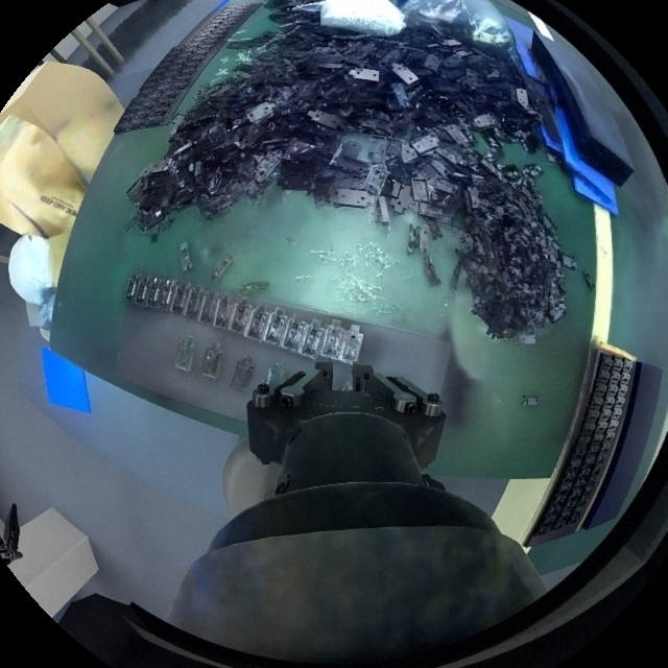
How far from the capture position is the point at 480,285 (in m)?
0.267

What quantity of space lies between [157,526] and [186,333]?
146.5 centimetres

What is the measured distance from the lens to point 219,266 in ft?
0.884

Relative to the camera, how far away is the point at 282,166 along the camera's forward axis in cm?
26.8

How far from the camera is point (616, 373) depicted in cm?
25.3

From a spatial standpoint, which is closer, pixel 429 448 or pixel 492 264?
pixel 429 448

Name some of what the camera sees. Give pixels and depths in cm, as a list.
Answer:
- finished housing [254,321]: 26.6 cm
- grey board [156,372]: 27.4 cm

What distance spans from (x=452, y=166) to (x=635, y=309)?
16.75 inches

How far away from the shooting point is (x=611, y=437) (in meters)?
0.257

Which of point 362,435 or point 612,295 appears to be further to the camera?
point 612,295

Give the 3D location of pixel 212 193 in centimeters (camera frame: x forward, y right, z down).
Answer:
(24.7, -12.9, -14.9)

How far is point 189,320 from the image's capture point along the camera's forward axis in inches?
10.74

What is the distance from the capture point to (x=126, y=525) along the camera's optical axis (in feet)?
3.264

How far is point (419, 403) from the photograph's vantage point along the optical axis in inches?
4.93

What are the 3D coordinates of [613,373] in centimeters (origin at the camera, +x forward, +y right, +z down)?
(25.2, 40.8, 5.7)

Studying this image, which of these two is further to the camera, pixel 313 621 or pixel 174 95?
pixel 174 95

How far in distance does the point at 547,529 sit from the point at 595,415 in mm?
189

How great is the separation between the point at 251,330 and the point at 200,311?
6.1cm
